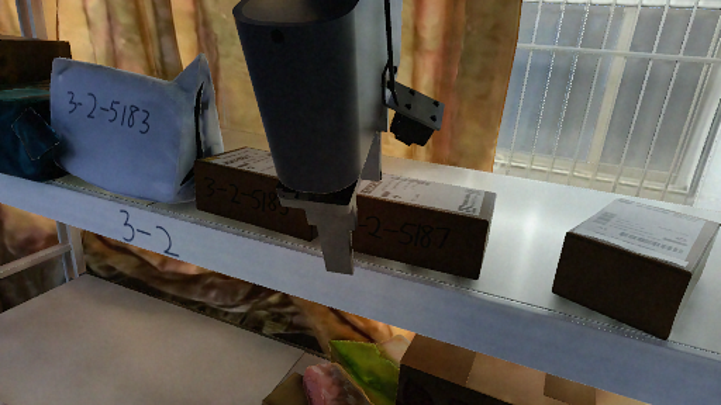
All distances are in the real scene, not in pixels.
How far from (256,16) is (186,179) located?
1.145 feet

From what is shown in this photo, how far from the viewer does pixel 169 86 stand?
468 mm

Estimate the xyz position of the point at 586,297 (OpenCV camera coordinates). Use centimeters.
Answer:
(17.9, 7.5, 34.5)

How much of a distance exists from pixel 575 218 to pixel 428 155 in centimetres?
35.5

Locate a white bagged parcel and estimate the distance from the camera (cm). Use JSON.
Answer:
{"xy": [142, 159], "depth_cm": 47.6}

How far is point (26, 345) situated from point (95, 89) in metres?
0.753

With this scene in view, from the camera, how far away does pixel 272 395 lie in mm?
725

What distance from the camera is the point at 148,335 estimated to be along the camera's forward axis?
995mm

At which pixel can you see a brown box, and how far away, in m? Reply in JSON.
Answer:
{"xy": [662, 256], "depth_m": 0.311}

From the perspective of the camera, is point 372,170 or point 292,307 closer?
point 372,170

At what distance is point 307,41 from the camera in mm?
158

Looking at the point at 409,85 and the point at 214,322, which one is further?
the point at 214,322

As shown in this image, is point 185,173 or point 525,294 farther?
point 185,173

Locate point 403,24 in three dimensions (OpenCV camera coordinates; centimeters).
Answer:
(7.0, -29.1, 71.4)

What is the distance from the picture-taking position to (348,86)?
179 mm

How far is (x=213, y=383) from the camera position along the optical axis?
0.876m

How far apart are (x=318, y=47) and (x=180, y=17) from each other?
87.9cm

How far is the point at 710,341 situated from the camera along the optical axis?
12.56 inches

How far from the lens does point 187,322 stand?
1.049m
